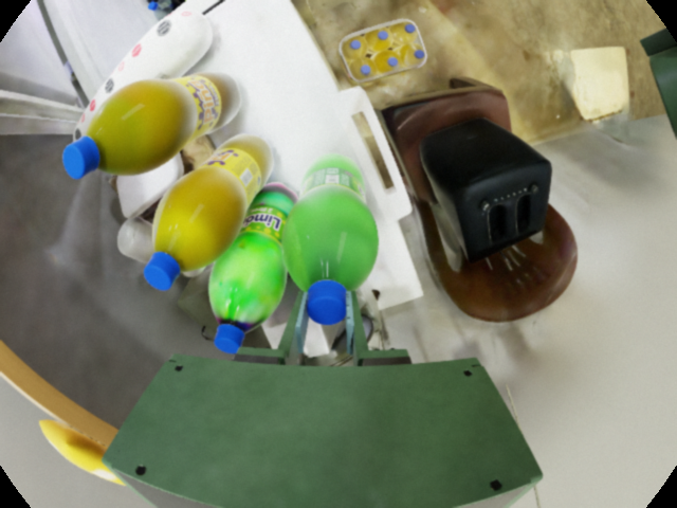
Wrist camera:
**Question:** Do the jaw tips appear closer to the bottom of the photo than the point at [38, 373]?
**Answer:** no

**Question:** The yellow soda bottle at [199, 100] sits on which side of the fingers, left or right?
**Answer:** left

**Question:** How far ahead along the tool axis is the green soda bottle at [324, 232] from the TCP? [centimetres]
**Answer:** 3.0

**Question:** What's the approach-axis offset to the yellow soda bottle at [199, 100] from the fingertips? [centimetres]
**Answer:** 11.1

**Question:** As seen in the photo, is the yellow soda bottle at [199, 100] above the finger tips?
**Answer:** yes

